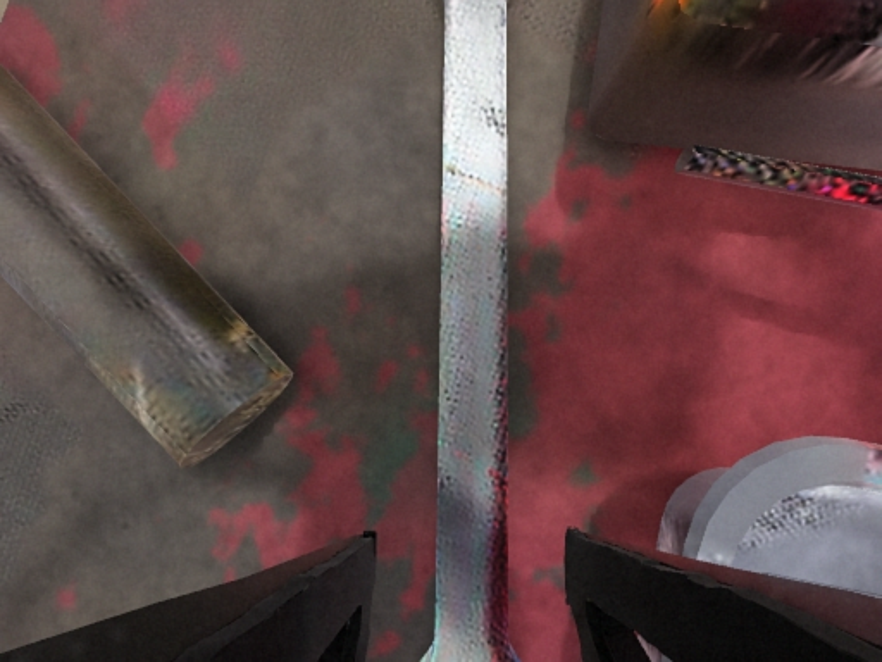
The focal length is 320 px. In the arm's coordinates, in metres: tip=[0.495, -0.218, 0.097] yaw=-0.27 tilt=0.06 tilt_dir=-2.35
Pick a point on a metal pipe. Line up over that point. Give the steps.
Metal pipe: at (193, 380)
Spot straight below the gripper: (461, 478)
Gap right in the picture ≈ -0.077 m
Gap up in the picture ≈ 0.038 m
Picture right, in the arm's axes = (cos(yaw), sin(yaw)) = (cos(-0.27), sin(-0.27)) = (0.964, -0.267)
Picture up, in the arm's axes = (-sin(yaw), cos(yaw)) = (0.267, 0.964)
Move = gap right × picture right + gap up × picture up = -0.077 × (0.964, -0.267) + 0.038 × (0.267, 0.964) = (-0.064, 0.057) m
New position = tip + move = (0.495, -0.218) + (-0.064, 0.057) = (0.431, -0.161) m
Distance to move = √((-0.064)² + 0.057²) = 0.086 m
Lined up already (within 0.02 m)? 0.086 ≥ 0.02, so no
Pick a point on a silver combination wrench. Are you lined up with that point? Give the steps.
Silver combination wrench: at (472, 402)
Spot straight below the gripper: (461, 478)
Gap right in the picture ≈ 0.004 m
Gap up in the picture ≈ 0.027 m
Picture right, in the arm's axes = (cos(yaw), sin(yaw)) = (cos(-0.27), sin(-0.27)) = (0.964, -0.267)
Picture up, in the arm's axes = (-sin(yaw), cos(yaw)) = (0.267, 0.964)
Move = gap right × picture right + gap up × picture up = 0.004 × (0.964, -0.267) + 0.027 × (0.267, 0.964) = (0.011, 0.025) m
New position = tip + move = (0.495, -0.218) + (0.011, 0.025) = (0.506, -0.193) m
Distance to move = √(0.011² + 0.025²) = 0.027 m
Lined up (within 0.02 m)? 0.027 ≥ 0.02, so no
